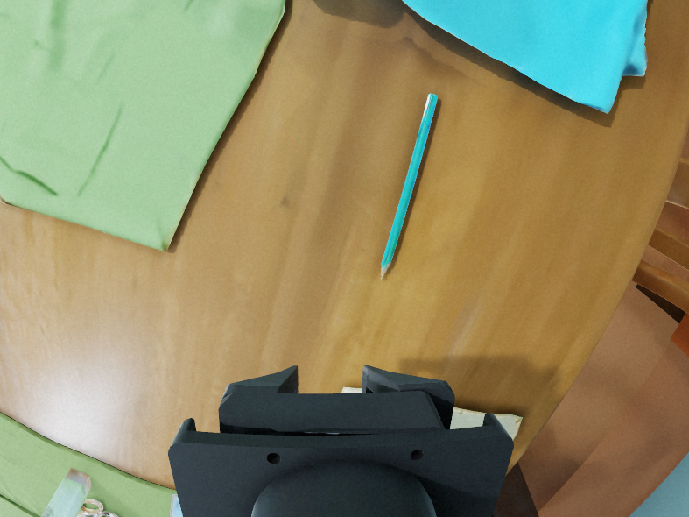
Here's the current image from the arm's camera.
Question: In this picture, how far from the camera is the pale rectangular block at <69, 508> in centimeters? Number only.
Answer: 34

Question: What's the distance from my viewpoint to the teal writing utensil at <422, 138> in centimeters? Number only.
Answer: 26

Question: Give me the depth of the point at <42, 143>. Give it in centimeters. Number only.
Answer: 24

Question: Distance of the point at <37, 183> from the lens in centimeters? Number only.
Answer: 26

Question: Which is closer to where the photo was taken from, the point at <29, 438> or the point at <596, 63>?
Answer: point at <596, 63>

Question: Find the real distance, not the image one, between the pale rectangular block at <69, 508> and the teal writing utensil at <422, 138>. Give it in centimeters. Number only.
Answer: 52

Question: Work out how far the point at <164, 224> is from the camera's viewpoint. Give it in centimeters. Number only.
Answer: 27

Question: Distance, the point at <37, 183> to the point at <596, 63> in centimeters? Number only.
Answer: 42

